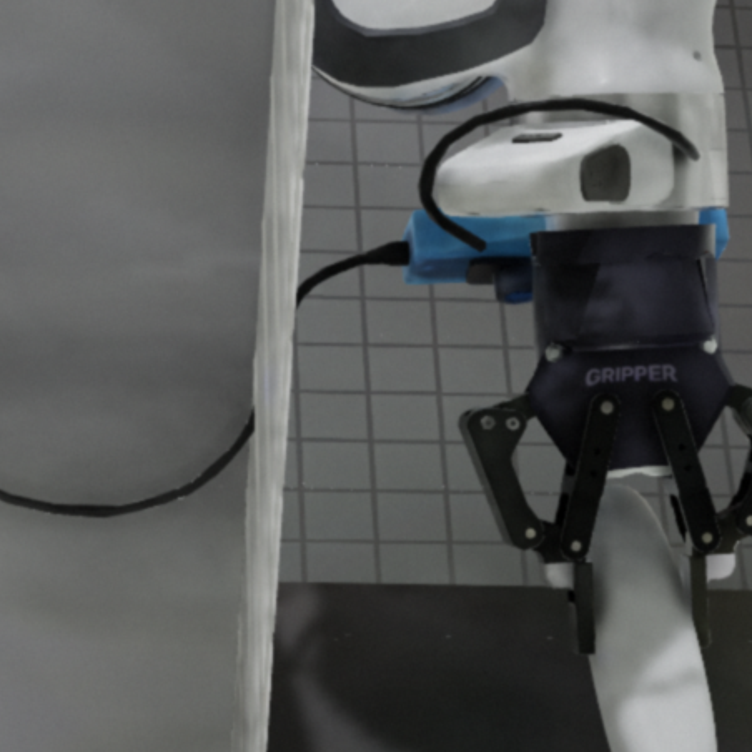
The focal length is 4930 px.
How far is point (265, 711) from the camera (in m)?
1.859
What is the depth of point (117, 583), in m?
2.106
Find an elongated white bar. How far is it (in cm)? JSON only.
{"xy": [633, 566], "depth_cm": 201.7}
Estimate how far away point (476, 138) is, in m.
3.749
